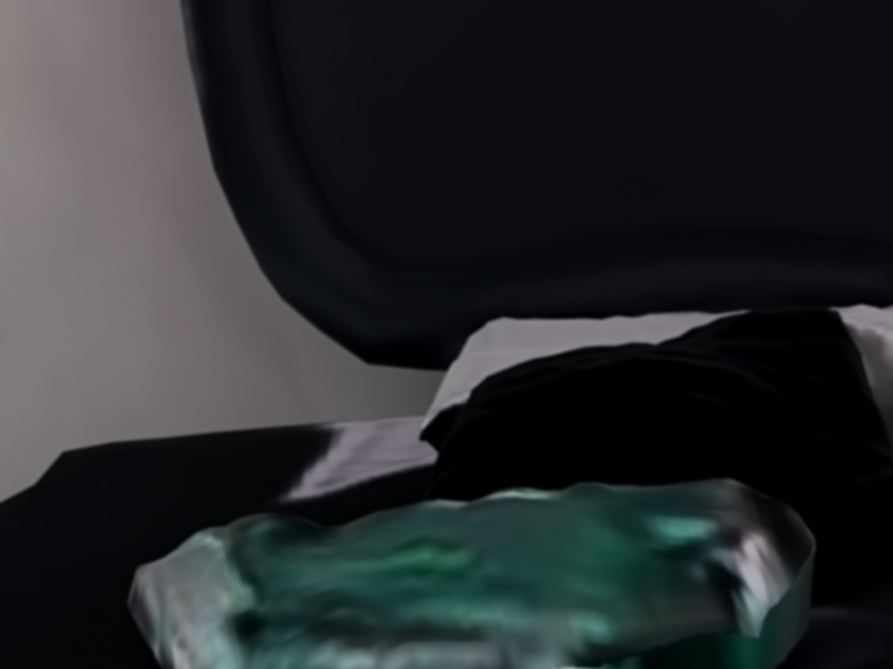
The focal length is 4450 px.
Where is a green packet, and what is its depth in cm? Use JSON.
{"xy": [585, 550], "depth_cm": 128.2}
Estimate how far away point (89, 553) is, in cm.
147.2
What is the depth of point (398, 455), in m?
1.554
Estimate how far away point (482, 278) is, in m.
1.641
